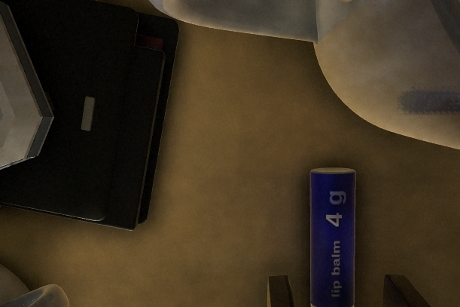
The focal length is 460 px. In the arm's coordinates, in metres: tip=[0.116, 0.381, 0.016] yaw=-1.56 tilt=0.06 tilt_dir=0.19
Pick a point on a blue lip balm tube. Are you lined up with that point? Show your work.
Blue lip balm tube: pixel (327, 265)
Spot straight below the gripper: (331, 291)
Gap right in the picture ≈ -0.002 m
Gap up in the picture ≈ 0.010 m
Picture right, in the arm's axes = (cos(yaw), sin(yaw)) = (cos(-1.56), sin(-1.56)) = (0.011, -1.000)
Picture up, in the arm's axes = (-sin(yaw), cos(yaw)) = (1.000, 0.011)
Move = gap right × picture right + gap up × picture up = -0.002 × (0.011, -1.000) + 0.010 × (1.000, 0.011) = (0.010, 0.002) m
Goal = tip + move = (0.116, 0.381) + (0.010, 0.002) = (0.126, 0.383) m
Distance to move = √(0.010² + 0.002²) = 0.010 m
Lined up (within 0.02 m)? 0.010 < 0.02, so yes
